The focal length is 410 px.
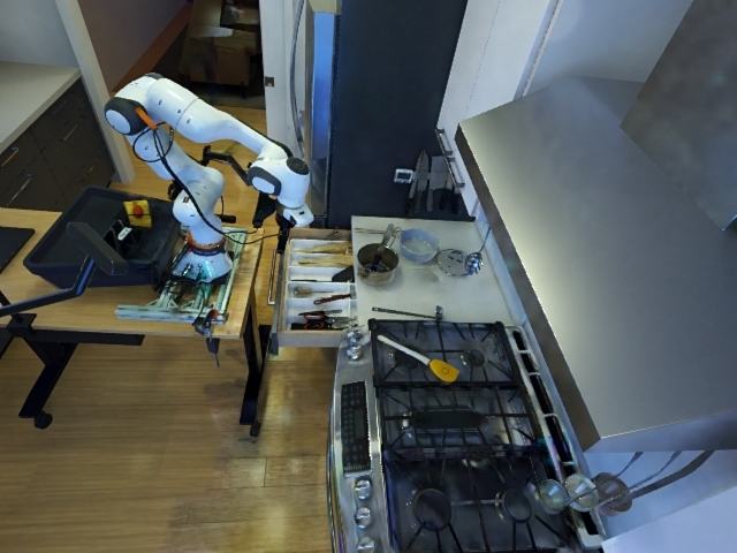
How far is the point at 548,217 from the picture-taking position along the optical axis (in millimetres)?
694

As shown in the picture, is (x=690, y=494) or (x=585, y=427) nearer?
(x=585, y=427)

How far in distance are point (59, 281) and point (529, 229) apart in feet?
5.125

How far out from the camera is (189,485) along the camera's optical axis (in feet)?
6.374

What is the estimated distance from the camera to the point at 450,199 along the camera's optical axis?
6.538ft

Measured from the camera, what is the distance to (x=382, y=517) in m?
1.105

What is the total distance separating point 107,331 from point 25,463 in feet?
3.516

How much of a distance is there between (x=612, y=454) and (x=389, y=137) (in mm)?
1357

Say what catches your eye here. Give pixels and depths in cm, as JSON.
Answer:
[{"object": "hanging ladle", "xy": [624, 499], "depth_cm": 79.2}, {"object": "cabinet door", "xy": [455, 93], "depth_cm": 146.0}, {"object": "black stove grate", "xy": [539, 441], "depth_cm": 127.8}, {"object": "open drawer", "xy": [279, 336], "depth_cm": 161.2}, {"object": "utensil tray", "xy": [321, 274], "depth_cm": 193.2}]

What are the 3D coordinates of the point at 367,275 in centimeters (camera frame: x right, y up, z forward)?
(-0.2, 0.2, 166.5)

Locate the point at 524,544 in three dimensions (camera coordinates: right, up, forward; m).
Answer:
(0.426, -0.732, 1.126)

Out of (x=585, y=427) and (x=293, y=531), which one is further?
(x=293, y=531)

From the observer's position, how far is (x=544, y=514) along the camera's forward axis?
1.185 m

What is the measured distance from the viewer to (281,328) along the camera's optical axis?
1637mm

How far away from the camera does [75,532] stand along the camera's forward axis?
176.8cm

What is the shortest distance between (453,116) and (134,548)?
2.182 m

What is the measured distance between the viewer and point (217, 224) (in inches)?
57.56

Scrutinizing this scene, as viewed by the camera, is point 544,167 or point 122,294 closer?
point 544,167
